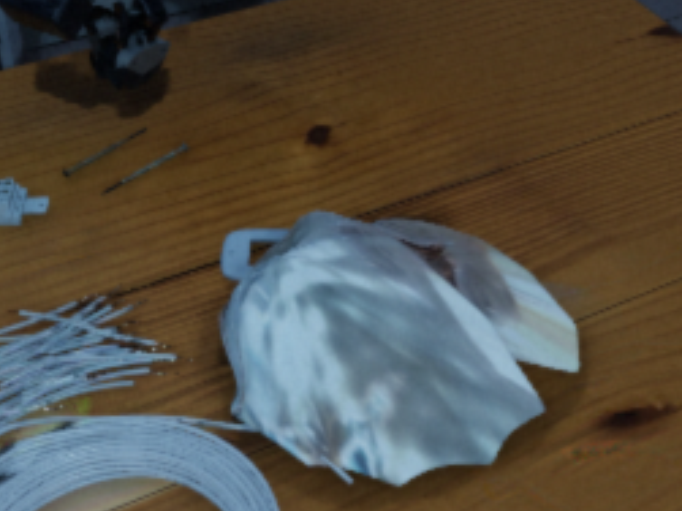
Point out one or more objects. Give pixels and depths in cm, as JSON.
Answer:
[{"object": "clear plastic bag", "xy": [403, 381], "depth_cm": 76.6}, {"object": "white socket module", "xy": [4, 205], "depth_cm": 93.2}]

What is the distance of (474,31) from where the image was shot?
3.921 feet

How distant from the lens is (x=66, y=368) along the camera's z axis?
0.818 meters

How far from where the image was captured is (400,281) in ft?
2.643

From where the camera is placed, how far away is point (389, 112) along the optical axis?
3.537ft

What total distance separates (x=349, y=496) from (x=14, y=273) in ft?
1.233

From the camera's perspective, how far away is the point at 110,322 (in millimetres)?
864

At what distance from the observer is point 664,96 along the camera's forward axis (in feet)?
3.623

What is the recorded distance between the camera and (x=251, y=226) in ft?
3.114

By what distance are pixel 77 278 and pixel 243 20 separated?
1.456 ft

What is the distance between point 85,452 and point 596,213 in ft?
1.733

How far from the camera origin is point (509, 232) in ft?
3.100

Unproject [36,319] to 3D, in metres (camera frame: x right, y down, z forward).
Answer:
(-0.255, 0.055, 0.861)

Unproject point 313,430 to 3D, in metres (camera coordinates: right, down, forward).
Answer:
(-0.019, 0.134, 0.754)

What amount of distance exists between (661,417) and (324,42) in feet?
1.997
